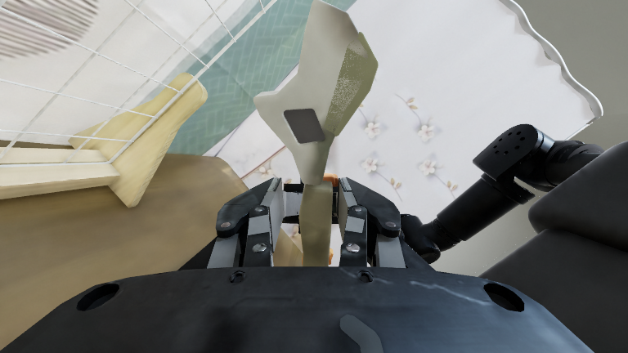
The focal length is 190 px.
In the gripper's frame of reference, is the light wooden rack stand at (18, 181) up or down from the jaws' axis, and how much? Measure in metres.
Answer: 0.010 metres down
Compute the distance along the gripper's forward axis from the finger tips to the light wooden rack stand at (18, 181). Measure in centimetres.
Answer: 5.4 centimetres
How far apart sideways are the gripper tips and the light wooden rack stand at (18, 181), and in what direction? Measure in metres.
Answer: 0.278 metres to the left
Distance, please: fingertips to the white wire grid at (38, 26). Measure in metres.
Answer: 0.211 metres
